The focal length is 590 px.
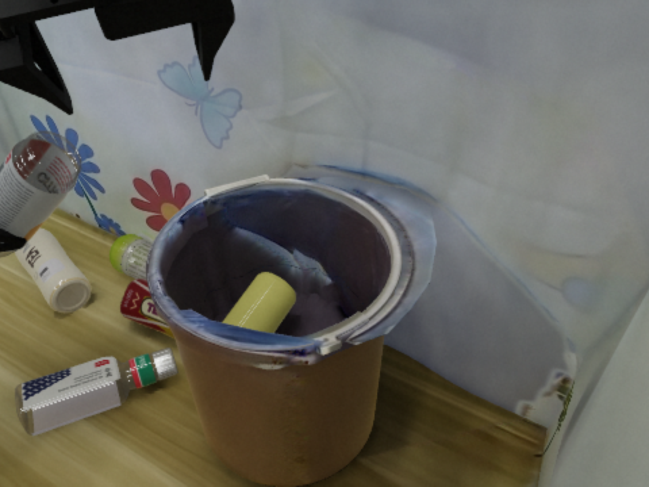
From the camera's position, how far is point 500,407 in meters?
0.775

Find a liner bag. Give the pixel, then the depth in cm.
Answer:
[189, 269], 66.4 cm

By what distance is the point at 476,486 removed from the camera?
695 millimetres

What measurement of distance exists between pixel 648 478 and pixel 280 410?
0.401 metres

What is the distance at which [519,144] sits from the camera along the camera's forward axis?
1.769ft

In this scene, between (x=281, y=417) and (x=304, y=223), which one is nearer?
(x=281, y=417)

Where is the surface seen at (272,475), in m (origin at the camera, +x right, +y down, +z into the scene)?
(-0.059, 0.262, 0.669)

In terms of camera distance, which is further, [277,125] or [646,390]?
[277,125]

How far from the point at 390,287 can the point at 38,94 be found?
338mm

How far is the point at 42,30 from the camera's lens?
30.78 inches

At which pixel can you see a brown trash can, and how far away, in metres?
(307, 417), 0.593 metres

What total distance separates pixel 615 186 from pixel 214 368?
0.387 m

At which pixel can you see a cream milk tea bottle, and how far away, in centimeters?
[60, 290], 85.9 centimeters

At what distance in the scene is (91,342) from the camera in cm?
85.1

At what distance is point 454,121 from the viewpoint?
1.905ft

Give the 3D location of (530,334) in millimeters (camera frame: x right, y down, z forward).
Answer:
(227, 101, 671)

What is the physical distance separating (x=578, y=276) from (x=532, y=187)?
0.347ft

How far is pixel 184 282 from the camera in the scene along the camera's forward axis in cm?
65.6

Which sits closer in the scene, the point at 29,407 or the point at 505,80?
the point at 505,80

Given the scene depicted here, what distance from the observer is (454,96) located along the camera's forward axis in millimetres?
561
